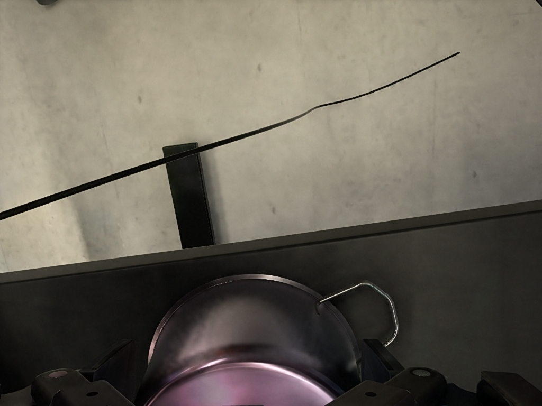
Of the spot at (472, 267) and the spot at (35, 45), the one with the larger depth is the spot at (35, 45).
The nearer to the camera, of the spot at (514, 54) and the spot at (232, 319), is the spot at (232, 319).
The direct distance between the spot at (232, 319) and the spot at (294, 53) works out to 29.3 inches.
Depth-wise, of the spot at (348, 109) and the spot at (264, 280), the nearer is the spot at (264, 280).
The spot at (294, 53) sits 31.7 inches from the camera.
